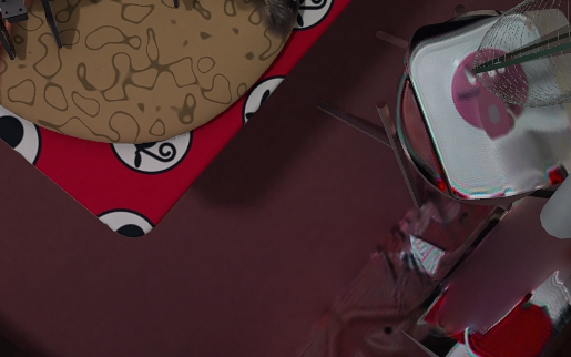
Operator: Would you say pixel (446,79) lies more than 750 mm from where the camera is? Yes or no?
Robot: Yes.
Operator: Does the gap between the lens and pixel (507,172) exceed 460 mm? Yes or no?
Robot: Yes.
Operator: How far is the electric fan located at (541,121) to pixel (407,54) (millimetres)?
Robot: 263
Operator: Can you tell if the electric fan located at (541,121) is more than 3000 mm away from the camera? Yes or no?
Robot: No.
